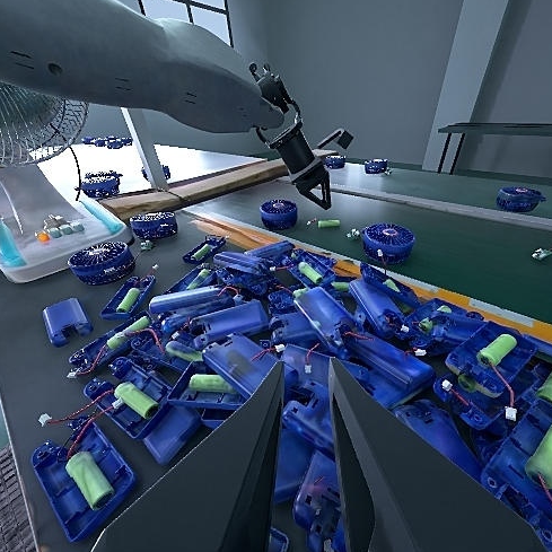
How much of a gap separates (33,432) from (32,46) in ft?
1.160

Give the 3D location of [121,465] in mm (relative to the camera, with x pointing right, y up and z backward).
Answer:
(-123, -158, -211)

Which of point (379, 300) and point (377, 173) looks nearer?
point (379, 300)

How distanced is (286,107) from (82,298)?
0.456 metres

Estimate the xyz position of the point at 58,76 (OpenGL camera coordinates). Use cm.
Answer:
(-21.0, 19.7, -27.8)

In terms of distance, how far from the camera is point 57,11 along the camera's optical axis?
254 millimetres

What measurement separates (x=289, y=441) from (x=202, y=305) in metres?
0.197

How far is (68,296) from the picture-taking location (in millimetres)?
437

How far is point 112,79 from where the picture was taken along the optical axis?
29.5cm

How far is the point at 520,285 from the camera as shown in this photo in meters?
0.322

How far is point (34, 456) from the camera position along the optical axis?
0.222 m

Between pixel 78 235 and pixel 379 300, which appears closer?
pixel 379 300

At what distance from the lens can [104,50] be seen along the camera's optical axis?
277mm

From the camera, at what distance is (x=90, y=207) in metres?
0.624

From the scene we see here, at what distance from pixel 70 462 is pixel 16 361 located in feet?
0.641

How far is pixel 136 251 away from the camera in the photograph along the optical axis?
0.550 meters

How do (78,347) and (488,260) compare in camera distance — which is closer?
(78,347)
